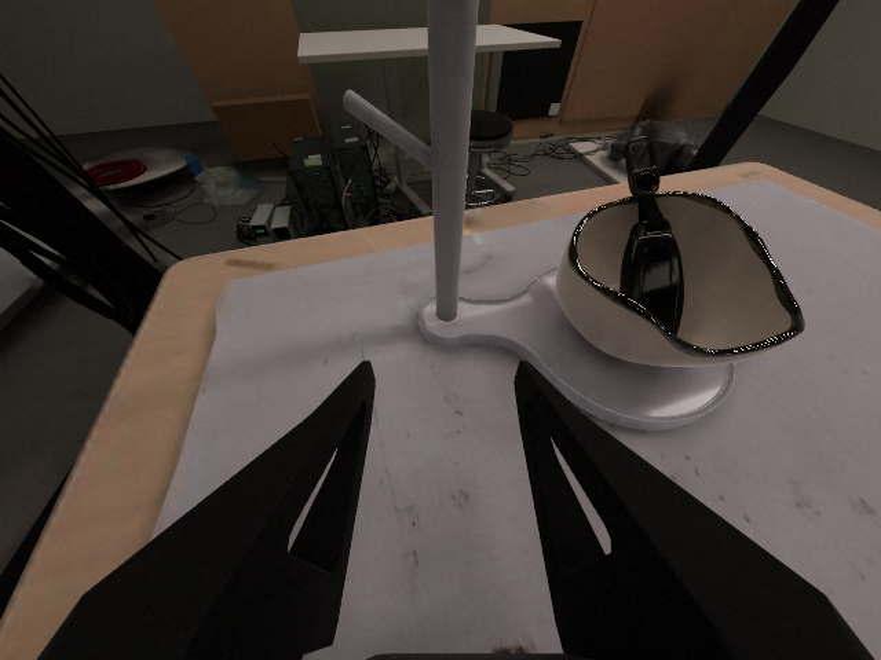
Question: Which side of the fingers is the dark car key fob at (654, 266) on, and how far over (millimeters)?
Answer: 152 mm right

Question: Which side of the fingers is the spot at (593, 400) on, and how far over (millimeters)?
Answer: 109 mm right

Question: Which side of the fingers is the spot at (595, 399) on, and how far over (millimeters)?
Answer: 111 mm right

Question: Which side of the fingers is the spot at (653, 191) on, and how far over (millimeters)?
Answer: 153 mm right

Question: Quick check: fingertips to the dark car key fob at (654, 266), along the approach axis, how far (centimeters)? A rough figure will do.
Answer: 10 cm

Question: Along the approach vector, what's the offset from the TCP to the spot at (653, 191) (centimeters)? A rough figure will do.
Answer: 14 cm

